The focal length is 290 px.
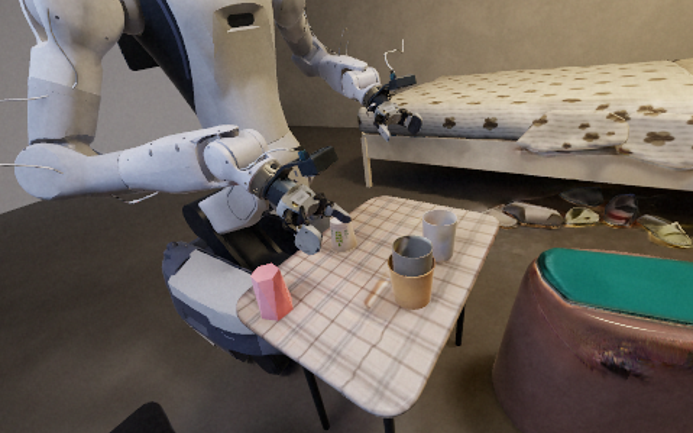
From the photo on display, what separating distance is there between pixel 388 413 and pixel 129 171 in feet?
1.895

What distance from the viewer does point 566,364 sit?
1.974ft

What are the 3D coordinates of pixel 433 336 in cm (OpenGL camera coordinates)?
(15.0, -20.8, -49.3)

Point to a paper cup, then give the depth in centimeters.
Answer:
(347,244), 73.0 centimeters

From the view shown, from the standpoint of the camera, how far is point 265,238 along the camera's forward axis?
1.142 meters

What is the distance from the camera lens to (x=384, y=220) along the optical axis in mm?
849

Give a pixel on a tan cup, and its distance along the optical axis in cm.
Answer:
[415, 294], 52.5 cm

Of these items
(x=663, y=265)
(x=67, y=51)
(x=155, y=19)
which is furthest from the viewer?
(x=663, y=265)

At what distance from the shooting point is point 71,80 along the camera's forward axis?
0.494 m

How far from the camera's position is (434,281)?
60.6 cm

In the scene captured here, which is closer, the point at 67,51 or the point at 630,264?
the point at 67,51

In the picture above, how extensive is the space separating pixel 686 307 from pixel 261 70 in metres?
0.996

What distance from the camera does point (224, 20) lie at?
0.587 meters

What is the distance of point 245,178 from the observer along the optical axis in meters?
0.513

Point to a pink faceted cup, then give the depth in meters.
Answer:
(272, 288), 0.543 meters

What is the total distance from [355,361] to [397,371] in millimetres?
70

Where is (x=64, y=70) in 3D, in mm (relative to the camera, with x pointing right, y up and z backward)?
(-472, 244, -485)

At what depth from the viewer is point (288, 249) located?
124.8cm

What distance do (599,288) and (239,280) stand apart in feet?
2.991

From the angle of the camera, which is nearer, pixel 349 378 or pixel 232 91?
pixel 349 378
